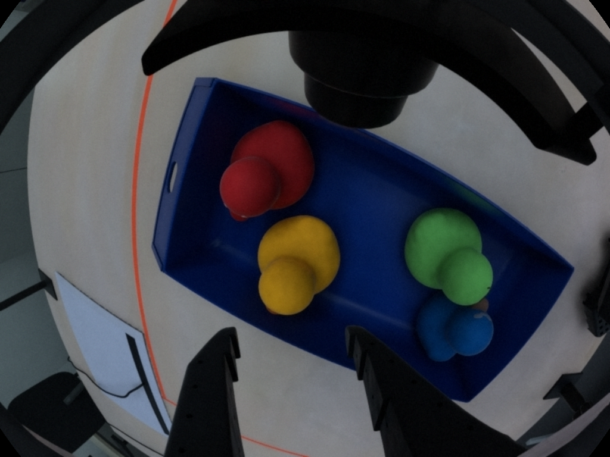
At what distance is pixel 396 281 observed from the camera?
140mm

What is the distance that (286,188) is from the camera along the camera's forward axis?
0.120 m

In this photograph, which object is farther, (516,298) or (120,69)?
(120,69)

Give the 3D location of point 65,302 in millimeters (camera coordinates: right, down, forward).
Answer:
(-372, 115, 251)

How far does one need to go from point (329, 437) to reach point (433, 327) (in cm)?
18.5

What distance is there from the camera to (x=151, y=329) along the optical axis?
205 millimetres

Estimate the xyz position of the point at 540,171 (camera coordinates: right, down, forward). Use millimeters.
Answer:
(149, -36, 106)

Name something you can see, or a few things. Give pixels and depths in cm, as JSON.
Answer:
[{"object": "green duck", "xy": [456, 255], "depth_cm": 10.1}, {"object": "yellow duck", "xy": [308, 261], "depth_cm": 12.2}, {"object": "white paper sheet", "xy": [119, 368], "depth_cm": 25.2}, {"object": "blue duck", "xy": [462, 332], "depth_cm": 10.1}, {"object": "red duck", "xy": [271, 174], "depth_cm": 10.5}]

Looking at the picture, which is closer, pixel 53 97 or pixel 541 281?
pixel 541 281

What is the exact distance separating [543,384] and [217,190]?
0.349 metres

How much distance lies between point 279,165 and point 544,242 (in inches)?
5.10

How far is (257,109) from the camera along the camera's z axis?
0.412 ft

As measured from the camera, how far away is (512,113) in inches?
0.43

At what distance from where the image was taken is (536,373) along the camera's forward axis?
5.41 inches

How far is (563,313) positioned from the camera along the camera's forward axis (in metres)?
0.121

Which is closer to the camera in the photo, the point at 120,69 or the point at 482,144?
the point at 482,144

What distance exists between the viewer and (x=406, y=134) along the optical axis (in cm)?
12.2
